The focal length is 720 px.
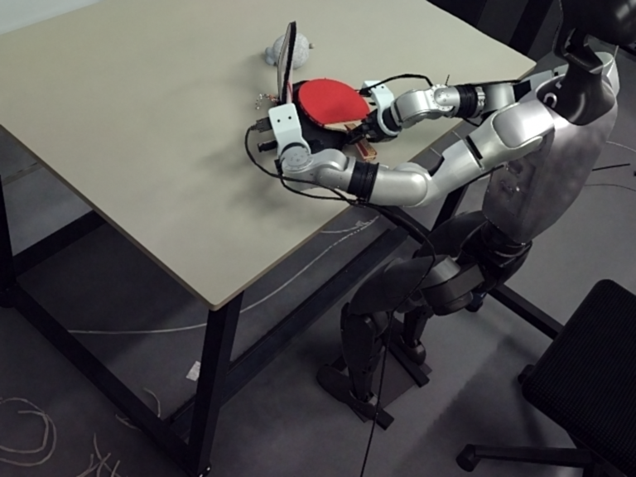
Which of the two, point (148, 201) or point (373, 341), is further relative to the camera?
point (373, 341)

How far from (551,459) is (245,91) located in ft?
3.96

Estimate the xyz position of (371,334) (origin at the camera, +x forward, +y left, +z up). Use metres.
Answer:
(1.703, -0.127, -0.229)

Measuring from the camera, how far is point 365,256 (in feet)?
7.54

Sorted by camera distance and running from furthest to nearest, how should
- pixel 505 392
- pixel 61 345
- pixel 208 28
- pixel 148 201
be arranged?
pixel 505 392 → pixel 61 345 → pixel 208 28 → pixel 148 201

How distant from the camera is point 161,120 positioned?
1.43 meters

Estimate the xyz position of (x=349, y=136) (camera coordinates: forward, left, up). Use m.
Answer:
(1.433, -0.062, 0.205)

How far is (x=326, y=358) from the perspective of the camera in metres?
2.06

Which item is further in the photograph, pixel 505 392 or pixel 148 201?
pixel 505 392

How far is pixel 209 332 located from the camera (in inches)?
50.83

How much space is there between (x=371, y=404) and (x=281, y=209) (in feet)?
2.64

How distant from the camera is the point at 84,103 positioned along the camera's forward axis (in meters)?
1.42

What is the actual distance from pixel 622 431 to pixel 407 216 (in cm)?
109.1

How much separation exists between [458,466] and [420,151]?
89.2cm

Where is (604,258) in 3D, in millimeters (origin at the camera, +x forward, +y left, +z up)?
(2605, -1043, -74)

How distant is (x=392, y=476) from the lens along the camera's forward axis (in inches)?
72.83

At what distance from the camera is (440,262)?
56.77 inches

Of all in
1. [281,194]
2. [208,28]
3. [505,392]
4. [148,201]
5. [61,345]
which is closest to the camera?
[148,201]

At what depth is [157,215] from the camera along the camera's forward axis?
1.25 metres

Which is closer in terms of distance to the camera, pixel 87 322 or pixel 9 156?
pixel 9 156

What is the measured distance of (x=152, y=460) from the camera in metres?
1.75

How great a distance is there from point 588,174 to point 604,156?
187.7 cm

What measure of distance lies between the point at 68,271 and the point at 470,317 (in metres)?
1.24
